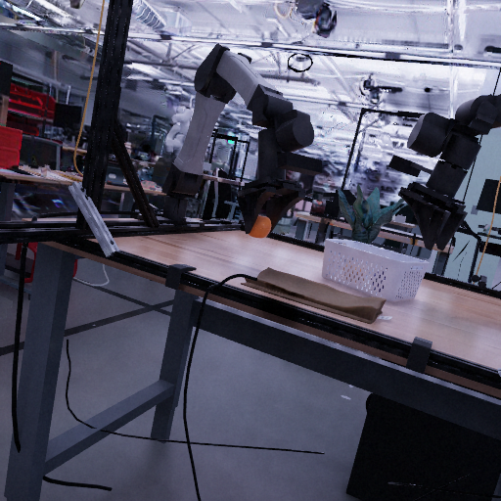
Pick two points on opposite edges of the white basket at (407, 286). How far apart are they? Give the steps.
True size: about 20.5 cm
Opposite edges: (324, 257), (419, 284)
Size in the image = sqrt((419 - 324)^2 + (284 - 257)^2) = 99 px
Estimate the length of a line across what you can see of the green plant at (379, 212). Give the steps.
True size: about 15.4 cm
Opposite edges: (343, 216), (399, 211)
Size in the image = sqrt((399 - 343)^2 + (216 - 211)^2) = 56 px
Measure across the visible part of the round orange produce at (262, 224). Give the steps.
True size: about 4.6 cm
Opposite edges: (256, 237), (267, 217)
Size in the image = sqrt((267 - 256)^2 + (237 - 217)^2) = 23 px
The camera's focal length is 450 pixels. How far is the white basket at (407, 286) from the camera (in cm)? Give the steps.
Depth = focal length * true size / size in the image = 450 * 20.5 / 99 = 93.2 cm
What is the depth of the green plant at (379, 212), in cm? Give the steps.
Depth = focal length * true size / size in the image = 450 * 15.4 / 56 = 123.8 cm
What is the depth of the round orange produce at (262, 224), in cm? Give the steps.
Depth = focal length * true size / size in the image = 450 * 4.6 / 23 = 90.0 cm
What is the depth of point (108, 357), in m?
2.27
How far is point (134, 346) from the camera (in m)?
2.46
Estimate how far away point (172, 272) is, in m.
0.78
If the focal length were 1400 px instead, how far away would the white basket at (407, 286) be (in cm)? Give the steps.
Depth = focal length * true size / size in the image = 1400 * 20.5 / 99 = 289.9 cm
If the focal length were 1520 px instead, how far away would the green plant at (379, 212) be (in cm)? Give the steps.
Depth = focal length * true size / size in the image = 1520 * 15.4 / 56 = 418.0 cm
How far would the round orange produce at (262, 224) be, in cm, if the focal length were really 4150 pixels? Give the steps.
Depth = focal length * true size / size in the image = 4150 * 4.6 / 23 = 830.0 cm
